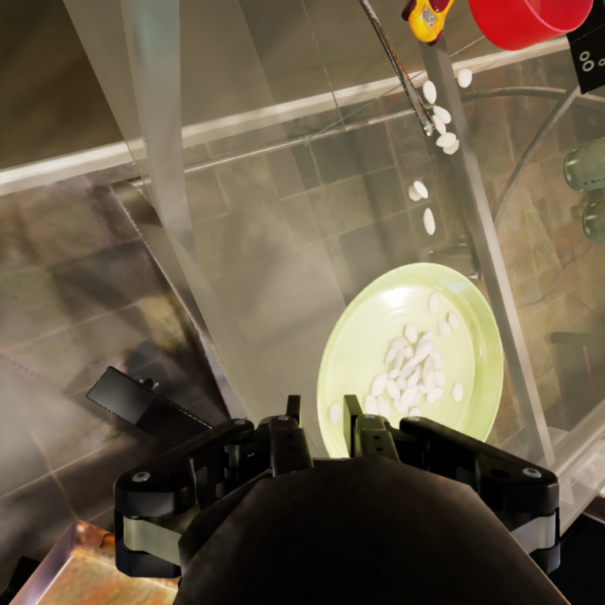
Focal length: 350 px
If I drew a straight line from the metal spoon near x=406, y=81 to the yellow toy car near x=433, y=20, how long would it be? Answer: 5.2 cm
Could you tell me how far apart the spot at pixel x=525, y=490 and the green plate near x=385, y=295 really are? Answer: 18.7 cm
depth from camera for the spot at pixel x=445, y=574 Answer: 4.2 cm
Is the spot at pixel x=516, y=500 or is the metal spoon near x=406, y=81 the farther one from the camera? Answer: the metal spoon near x=406, y=81
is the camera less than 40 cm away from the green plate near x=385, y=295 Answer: yes
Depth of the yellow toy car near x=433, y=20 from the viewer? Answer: 27.5 cm
